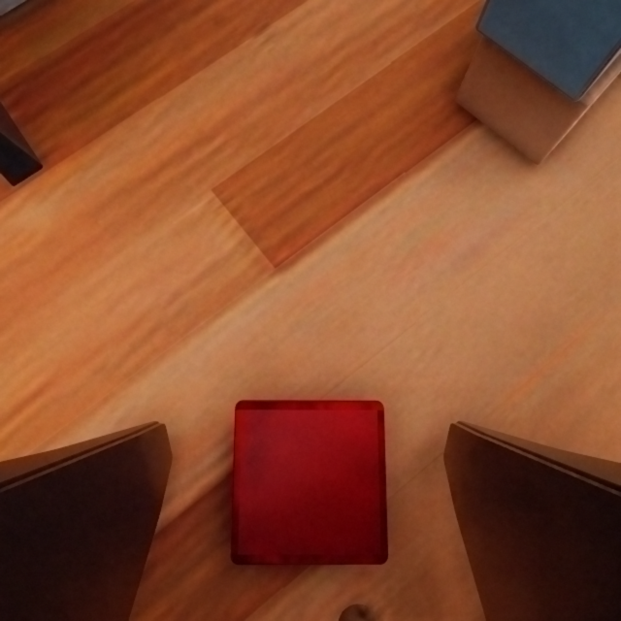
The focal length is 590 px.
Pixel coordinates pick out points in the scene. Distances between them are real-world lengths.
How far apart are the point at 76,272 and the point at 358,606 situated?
4.14 inches

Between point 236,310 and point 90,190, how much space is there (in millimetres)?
51

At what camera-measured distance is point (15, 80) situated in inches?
6.36

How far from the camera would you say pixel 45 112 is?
0.16 m

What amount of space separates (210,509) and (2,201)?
0.10 m

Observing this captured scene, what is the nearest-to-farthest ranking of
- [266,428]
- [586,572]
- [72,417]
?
[586,572]
[266,428]
[72,417]

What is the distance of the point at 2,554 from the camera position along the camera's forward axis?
0.200 feet

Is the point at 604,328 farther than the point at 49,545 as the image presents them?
Yes

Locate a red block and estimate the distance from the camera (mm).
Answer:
(279, 457), 111 mm

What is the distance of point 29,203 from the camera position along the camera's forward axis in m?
0.15

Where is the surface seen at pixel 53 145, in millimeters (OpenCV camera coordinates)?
(-69, -44, 157)

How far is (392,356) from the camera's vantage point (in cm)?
14.5

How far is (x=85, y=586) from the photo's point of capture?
0.08m

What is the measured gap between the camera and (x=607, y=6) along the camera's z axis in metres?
0.11

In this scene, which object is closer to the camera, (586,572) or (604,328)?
(586,572)

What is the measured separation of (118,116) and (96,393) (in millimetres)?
75

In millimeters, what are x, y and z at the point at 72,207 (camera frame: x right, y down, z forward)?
(-62, -27, 153)

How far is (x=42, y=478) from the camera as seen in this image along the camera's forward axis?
69 mm
